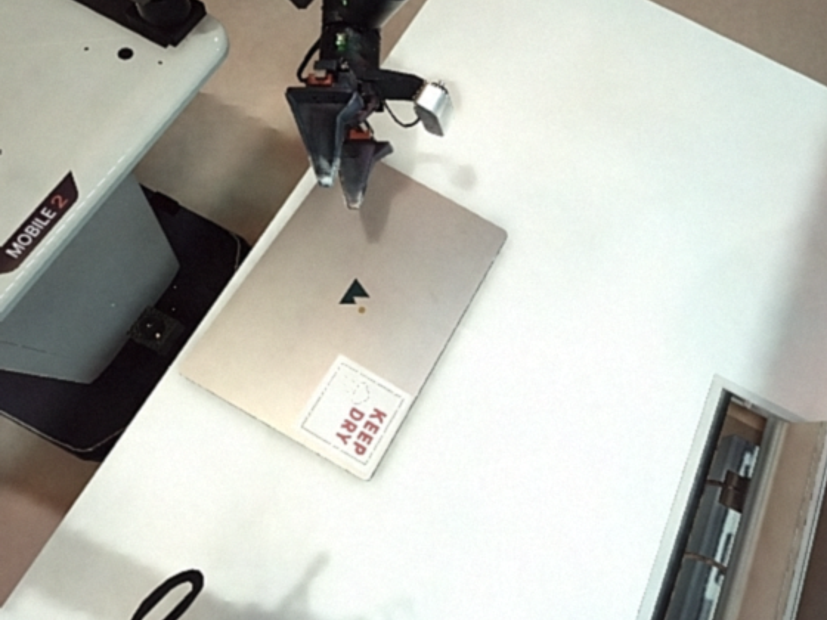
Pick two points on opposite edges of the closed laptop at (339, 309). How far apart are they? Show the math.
Actual size ≈ 32.1 cm
Edge pixels: (272, 428), (413, 178)
Apparent size = √((413 - 272)² + (428 - 178)²) = 287 px
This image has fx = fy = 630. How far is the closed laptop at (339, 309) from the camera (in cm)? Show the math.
Depth = focal length · actual size / apparent size = 630 · 32.1 / 287 = 70.5 cm
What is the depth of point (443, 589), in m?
0.624
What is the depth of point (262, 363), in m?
0.653
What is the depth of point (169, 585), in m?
0.339
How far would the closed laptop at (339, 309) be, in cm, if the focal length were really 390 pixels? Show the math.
Depth = focal length · actual size / apparent size = 390 · 32.1 / 287 = 43.6 cm
